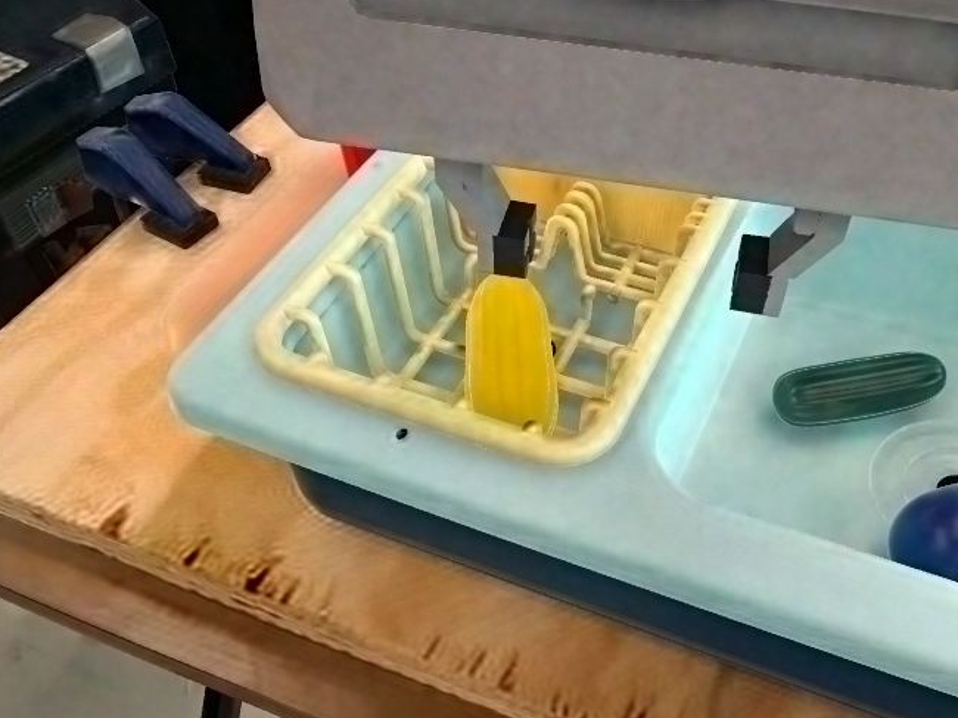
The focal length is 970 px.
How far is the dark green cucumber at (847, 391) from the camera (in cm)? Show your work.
Real size ≈ 6.7 cm
Endpoints: (772, 404), (947, 374)
Size in the image = √((947 - 772)² + (404 - 374)²) = 178 px
Depth = focal length · real size / size in the image = 970 · 6.7 / 178 = 36.5 cm
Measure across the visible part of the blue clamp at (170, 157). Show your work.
Real size ≈ 7.5 cm
Endpoints: (118, 213), (209, 118)
Size in the image = √((209 - 118)² + (213 - 118)²) = 132 px
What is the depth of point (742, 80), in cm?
22.5
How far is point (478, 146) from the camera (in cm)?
25.1
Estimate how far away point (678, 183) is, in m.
0.249
